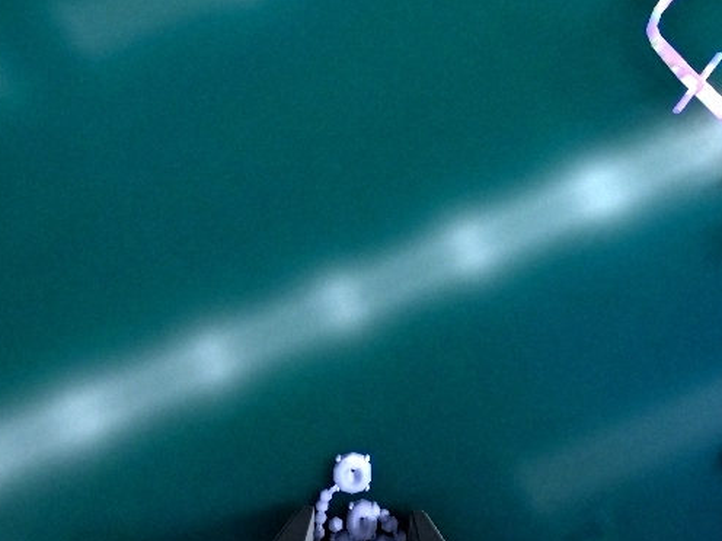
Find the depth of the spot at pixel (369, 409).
98 mm
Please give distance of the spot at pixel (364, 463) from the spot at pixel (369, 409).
11 mm
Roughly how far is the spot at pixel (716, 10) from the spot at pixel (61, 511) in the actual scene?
177 mm
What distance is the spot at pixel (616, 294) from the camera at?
95 mm
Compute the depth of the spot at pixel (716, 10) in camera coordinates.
91 mm
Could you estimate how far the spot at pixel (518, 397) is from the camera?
97 mm
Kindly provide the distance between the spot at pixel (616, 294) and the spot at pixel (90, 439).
118 mm
